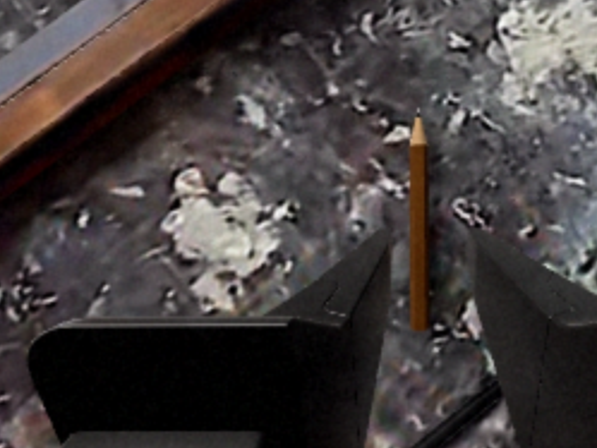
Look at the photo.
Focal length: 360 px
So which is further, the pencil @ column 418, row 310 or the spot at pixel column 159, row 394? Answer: The pencil @ column 418, row 310.
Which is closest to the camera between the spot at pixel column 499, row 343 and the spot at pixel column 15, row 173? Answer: The spot at pixel column 499, row 343.
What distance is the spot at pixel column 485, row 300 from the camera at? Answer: 8.3 centimeters.
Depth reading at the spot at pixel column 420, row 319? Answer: 13.1 centimeters.
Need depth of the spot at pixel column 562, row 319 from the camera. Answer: 4.9 centimeters.
